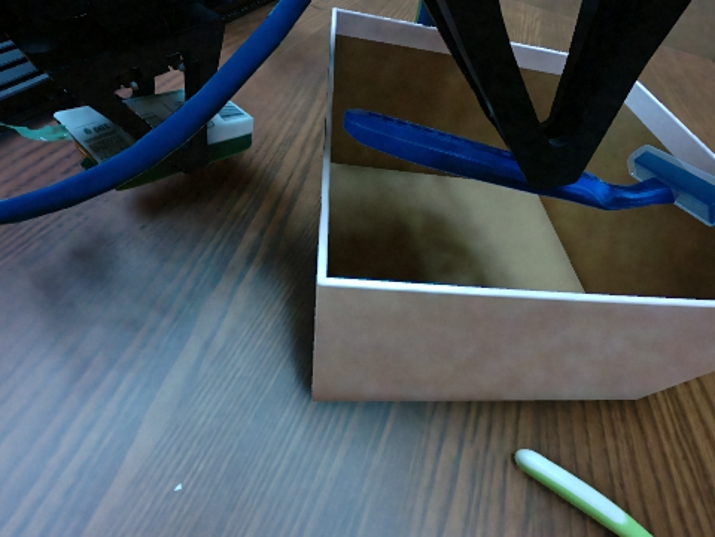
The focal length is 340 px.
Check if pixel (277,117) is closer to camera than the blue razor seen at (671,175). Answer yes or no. No.
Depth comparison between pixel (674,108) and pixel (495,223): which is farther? pixel (674,108)
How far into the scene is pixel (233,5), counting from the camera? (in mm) 393
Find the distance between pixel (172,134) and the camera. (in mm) 85
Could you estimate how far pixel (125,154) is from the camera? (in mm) 84
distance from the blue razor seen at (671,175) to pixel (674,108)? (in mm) 537
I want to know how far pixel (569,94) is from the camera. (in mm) 99
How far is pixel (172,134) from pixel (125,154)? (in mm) 11
